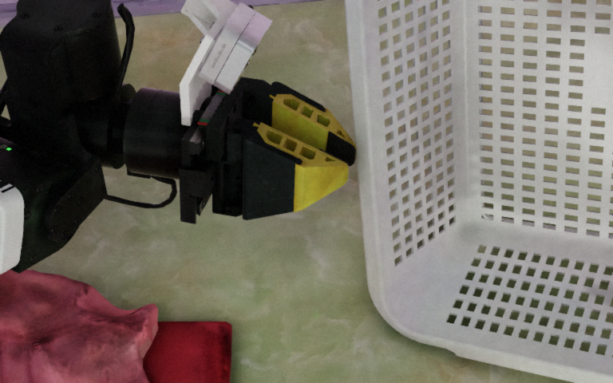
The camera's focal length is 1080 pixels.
What's the distance between the point at [79, 148] and the white plastic bin seen at [415, 292], in centimeters? Reply in plain English.
Straight-line distance, the point at [79, 148] to the white plastic bin seen at [415, 292]: 25.5 centimetres.
What's the distance between the point at [18, 320] and the point at [574, 313], in centimeters? Reply in plain English.
Straight-line distance, the point at [18, 320] to the point at [574, 313]: 36.5 centimetres.
What's the distance between the point at [332, 73] and the point at [566, 64], in centimeters? Reply in plain English.
Straight-line distance, the point at [332, 73] to the point at [566, 64]: 24.9 centimetres.
What's the distance between the point at [155, 39] and the point at [489, 100], in centimeters? Reply in plain English.
Straight-line distance, the point at [155, 39] to the point at [489, 100]: 29.8 centimetres.
Who's farther from the camera here, the point at [489, 100] or the point at [574, 313]? Reply in plain English.
From the camera's viewpoint, the farther of the point at [489, 100] and the point at [574, 313] is the point at [489, 100].
